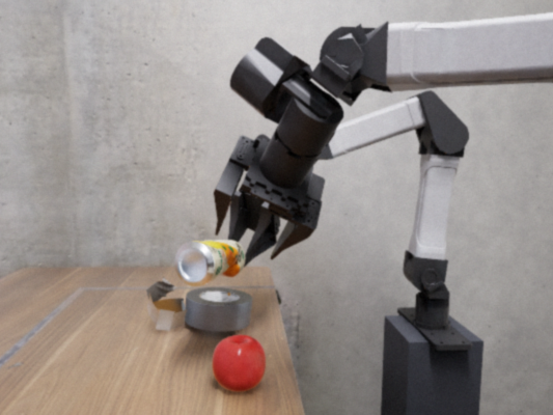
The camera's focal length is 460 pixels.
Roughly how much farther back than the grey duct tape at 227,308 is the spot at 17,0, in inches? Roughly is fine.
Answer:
16 inches
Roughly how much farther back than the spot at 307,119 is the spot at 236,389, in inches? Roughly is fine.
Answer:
7 inches
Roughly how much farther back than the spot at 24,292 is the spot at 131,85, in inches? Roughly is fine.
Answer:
8 inches
